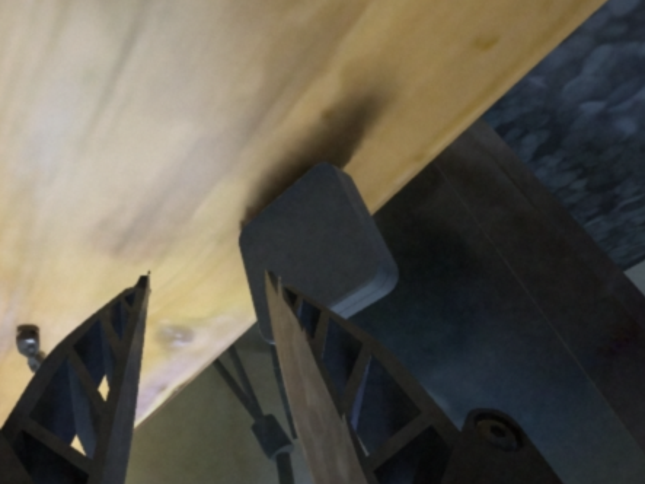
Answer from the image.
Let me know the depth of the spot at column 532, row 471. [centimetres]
around 7.7 centimetres

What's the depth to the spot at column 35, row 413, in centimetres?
around 7.4 centimetres

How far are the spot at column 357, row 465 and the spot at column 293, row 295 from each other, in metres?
around 0.048 metres

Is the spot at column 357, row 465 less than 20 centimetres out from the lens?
yes

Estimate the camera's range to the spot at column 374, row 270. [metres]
around 0.168 metres

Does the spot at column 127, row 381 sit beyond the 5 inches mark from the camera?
no

